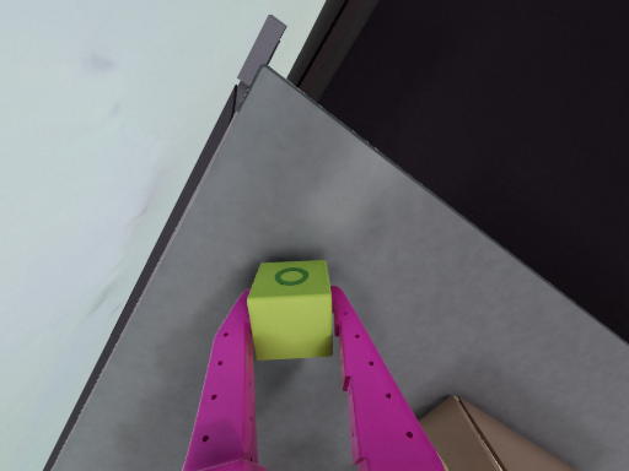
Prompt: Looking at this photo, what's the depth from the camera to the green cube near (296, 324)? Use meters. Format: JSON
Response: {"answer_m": 0.093}

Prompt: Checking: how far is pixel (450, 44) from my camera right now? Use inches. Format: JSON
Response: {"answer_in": 28.5}

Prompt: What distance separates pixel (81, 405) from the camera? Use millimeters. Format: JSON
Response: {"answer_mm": 165}

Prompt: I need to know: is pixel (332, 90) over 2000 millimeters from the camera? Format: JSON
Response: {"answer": false}

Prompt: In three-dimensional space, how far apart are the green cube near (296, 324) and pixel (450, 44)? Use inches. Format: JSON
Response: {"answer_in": 37.8}

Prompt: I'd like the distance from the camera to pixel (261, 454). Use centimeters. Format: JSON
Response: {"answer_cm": 18.0}

